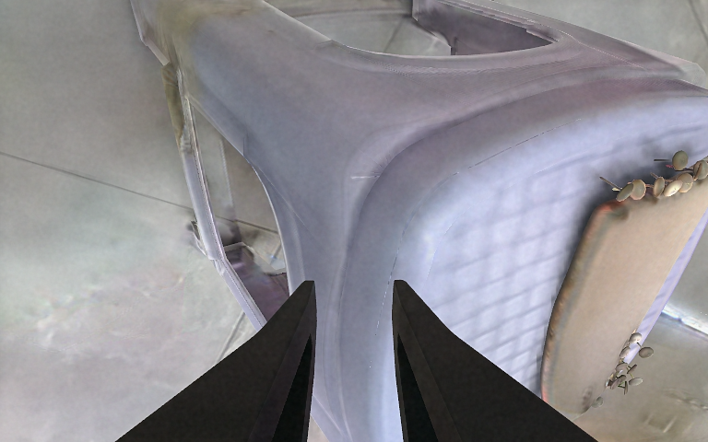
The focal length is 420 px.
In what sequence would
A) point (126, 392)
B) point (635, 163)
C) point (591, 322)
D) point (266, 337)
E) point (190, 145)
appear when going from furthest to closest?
point (126, 392) > point (190, 145) > point (591, 322) > point (635, 163) > point (266, 337)

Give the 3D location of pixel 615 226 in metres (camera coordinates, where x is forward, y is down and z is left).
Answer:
(0.215, 0.003, -0.135)

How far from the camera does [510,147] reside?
19.0 cm

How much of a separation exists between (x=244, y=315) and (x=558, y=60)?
25.87 inches

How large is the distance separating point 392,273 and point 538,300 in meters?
0.116

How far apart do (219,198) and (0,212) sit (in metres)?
0.260

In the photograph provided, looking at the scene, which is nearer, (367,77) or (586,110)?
(586,110)

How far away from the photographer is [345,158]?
0.626 feet

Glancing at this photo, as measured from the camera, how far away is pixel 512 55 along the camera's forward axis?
0.253m

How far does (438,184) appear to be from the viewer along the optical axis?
0.581ft

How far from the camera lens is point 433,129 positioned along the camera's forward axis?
0.202m

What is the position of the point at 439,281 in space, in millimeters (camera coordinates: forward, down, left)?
(192, 28, -39)

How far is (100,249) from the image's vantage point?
1.923ft

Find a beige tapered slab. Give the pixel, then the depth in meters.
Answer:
(641,219), 0.218 meters

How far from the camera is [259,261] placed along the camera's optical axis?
622 mm

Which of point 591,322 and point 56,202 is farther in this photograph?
point 56,202

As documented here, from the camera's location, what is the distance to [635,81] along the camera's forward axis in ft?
0.834

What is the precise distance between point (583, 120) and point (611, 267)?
89 mm
